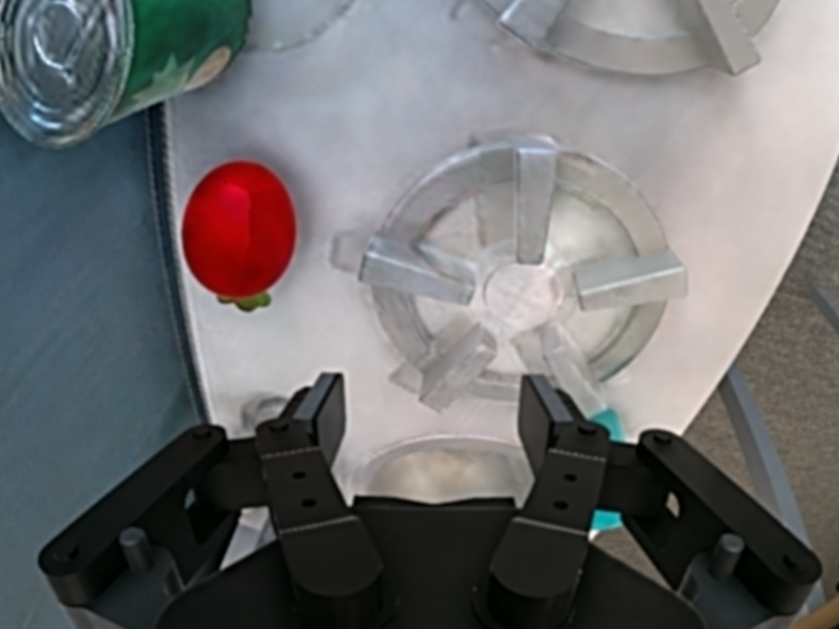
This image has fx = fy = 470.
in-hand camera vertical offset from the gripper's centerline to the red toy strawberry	up 5.1 cm
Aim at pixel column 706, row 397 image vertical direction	down
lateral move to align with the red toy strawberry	left 6.5 cm
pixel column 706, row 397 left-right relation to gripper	right
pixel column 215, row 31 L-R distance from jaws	left 7.2 cm
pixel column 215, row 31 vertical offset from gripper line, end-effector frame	up 12.6 cm
